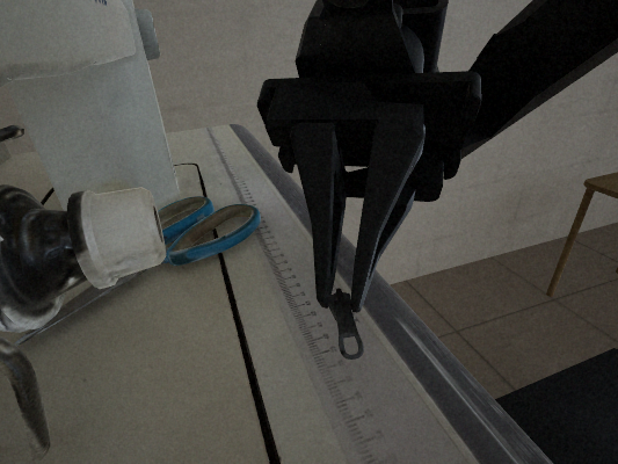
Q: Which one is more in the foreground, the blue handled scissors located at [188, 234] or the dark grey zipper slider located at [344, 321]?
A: The dark grey zipper slider
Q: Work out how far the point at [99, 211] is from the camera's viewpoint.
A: 59 millimetres
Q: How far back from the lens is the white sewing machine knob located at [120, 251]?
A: 59 millimetres
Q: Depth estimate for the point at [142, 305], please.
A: 230 millimetres
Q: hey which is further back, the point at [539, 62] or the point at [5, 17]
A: The point at [539, 62]
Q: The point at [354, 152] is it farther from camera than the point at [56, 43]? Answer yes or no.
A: Yes
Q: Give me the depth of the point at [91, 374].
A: 183 millimetres
